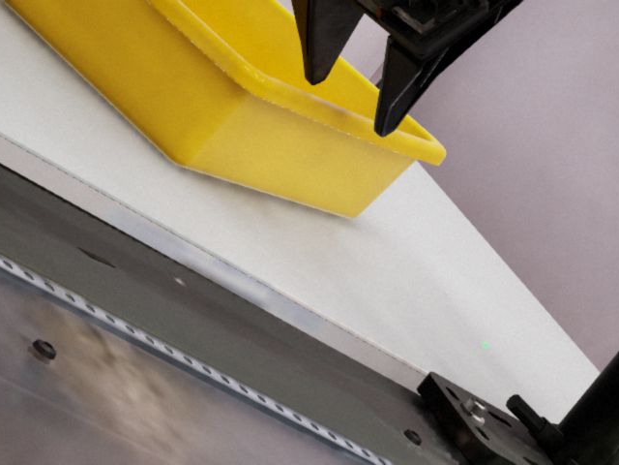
[INFO] distance camera to the surface at (503,225): 5.9 feet
[INFO] distance camera to the surface at (534,102): 6.0 feet
[INFO] the surface at (583,139) camera distance: 5.8 feet
[INFO] estimated 3D distance, the surface at (31,26) to the surface at (534,102): 2.1 feet
[INFO] depth to the surface at (348,237): 4.5 feet
[INFO] nearer the camera, the surface at (79,72) or the surface at (541,89): the surface at (79,72)
[INFO] the surface at (31,26) depth value: 4.2 feet
